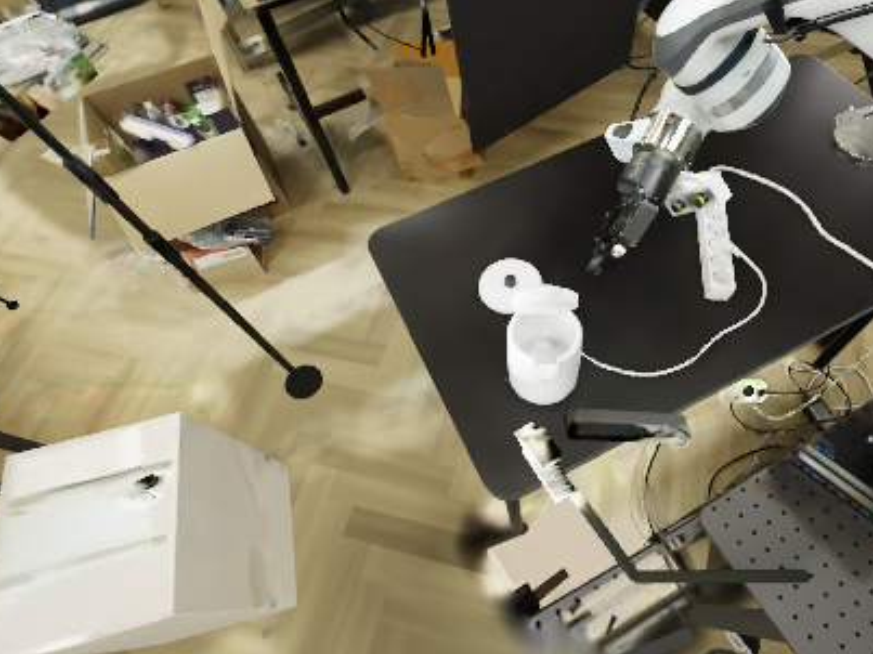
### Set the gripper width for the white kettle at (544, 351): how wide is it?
12 cm

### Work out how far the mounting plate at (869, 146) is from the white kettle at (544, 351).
93 cm

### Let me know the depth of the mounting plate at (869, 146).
109 cm

